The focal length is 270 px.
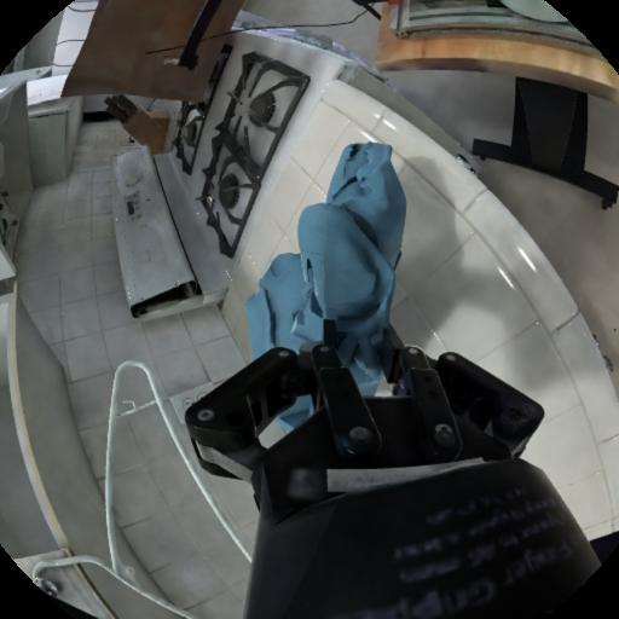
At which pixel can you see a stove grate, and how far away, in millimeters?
(224, 250), 626 millimeters

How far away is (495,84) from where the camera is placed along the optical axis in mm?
650

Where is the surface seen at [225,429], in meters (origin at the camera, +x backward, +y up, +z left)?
(-0.071, -0.035, 0.025)

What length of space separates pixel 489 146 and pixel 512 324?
951mm

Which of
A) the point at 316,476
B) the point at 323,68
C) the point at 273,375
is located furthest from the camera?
the point at 323,68

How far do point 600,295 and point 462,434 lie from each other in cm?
119.1

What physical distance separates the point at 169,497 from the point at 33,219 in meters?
0.96

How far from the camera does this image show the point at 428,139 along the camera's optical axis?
0.24 meters

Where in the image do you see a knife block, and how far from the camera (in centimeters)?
[140, 119], 75.8 centimeters

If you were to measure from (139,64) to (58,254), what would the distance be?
574 millimetres

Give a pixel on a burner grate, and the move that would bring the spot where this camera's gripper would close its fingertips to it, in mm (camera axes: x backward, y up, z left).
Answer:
(250,58), offset (-228, 568, 159)

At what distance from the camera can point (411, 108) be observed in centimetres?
41.1

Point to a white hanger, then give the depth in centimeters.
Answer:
[111, 422], 20.2 centimeters

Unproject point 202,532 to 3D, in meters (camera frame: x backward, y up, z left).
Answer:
(-0.383, -0.457, 0.219)

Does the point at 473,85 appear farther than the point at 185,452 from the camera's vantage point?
Yes

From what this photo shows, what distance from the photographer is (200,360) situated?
616 mm

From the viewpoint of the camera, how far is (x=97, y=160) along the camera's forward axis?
0.81 metres

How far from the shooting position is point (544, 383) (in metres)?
0.20

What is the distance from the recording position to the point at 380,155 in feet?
0.56

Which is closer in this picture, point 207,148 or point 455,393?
point 455,393

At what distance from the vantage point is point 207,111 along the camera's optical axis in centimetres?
59.5
